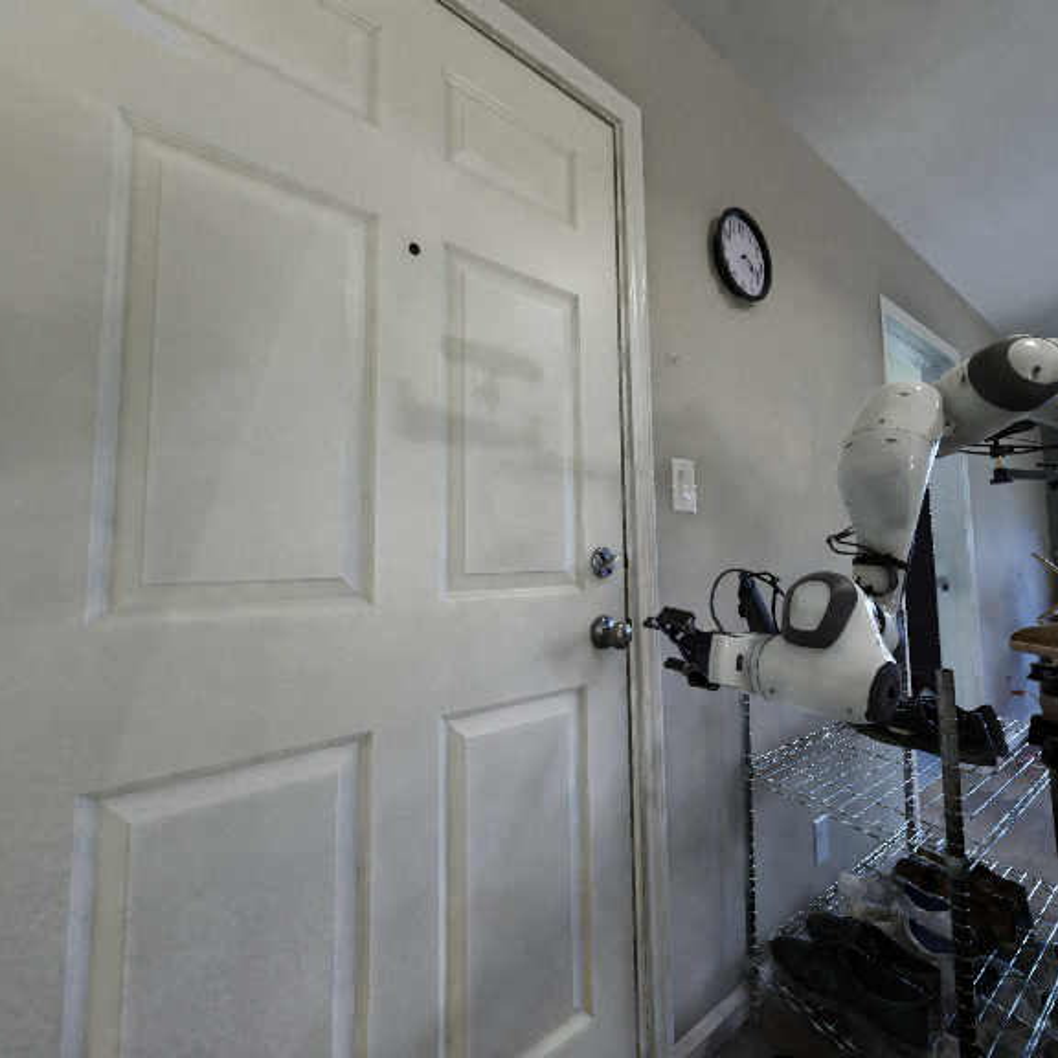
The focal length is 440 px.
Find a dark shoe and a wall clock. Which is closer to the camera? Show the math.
Dark shoe: pixel (845, 970), depth ≈ 88.8 cm
Wall clock: pixel (744, 241), depth ≈ 120.8 cm
Depths: 88.8 < 120.8
Answer: dark shoe
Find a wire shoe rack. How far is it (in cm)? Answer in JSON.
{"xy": [945, 691], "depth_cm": 73.2}
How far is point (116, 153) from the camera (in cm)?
51.9
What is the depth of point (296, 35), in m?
0.636
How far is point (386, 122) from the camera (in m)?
0.702
